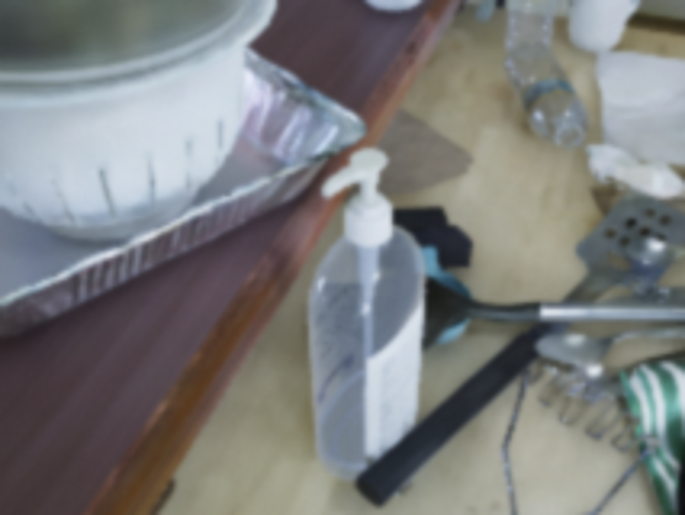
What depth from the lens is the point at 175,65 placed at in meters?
0.477

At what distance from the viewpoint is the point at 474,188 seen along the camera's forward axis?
2.928 feet

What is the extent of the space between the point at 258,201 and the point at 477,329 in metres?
0.262

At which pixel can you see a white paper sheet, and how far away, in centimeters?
(644, 114), 99.8 centimeters

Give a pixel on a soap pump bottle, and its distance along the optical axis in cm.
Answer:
[342,329], 50.9 cm

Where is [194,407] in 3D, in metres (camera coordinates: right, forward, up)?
(-0.087, 0.496, -0.088)

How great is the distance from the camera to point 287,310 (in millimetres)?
758

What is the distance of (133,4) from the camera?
42.8 centimetres

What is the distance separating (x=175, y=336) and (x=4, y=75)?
0.611ft

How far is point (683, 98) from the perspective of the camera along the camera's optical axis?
3.367ft

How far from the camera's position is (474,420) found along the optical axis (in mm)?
662

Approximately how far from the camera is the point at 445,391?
0.684 meters

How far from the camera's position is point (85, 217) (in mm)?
533

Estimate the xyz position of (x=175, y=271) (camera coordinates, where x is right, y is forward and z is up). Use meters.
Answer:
(-0.115, 0.567, -0.008)

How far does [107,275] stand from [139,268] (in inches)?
1.04
